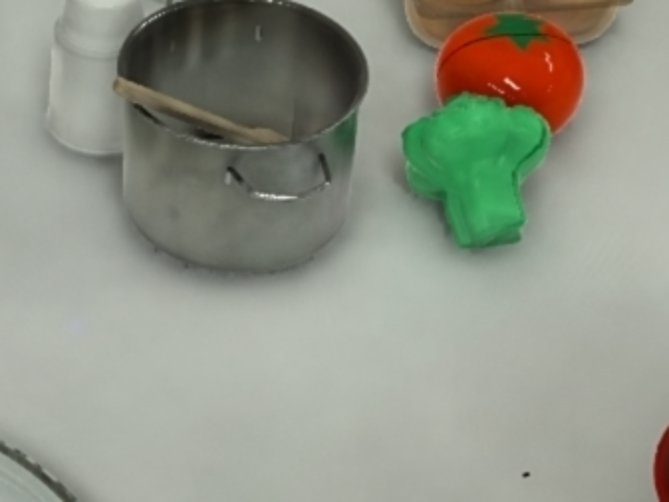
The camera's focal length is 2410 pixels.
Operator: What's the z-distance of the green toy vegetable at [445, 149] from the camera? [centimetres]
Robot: I'd say 92.9 centimeters.
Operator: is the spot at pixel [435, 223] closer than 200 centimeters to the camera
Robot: Yes
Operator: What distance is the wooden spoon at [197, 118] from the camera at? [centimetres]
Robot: Approximately 90.5 centimeters.
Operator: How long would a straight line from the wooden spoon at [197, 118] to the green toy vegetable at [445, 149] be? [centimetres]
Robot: That's roughly 9.8 centimeters.
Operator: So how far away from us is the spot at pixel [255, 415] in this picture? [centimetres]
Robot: It's about 87.2 centimeters away.
